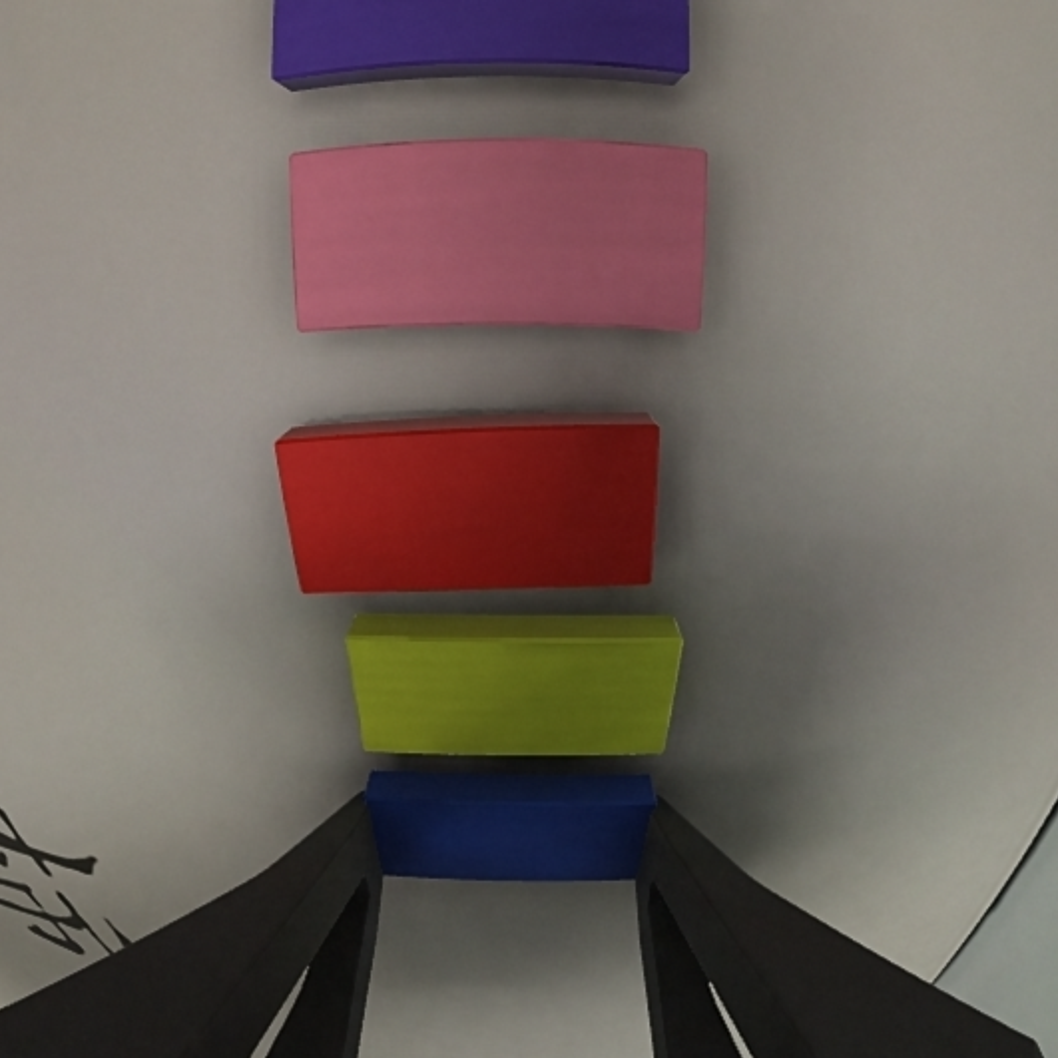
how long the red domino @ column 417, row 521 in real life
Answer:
4 cm
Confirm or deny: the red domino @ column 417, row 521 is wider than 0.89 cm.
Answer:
Yes
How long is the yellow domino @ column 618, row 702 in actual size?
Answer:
4 cm
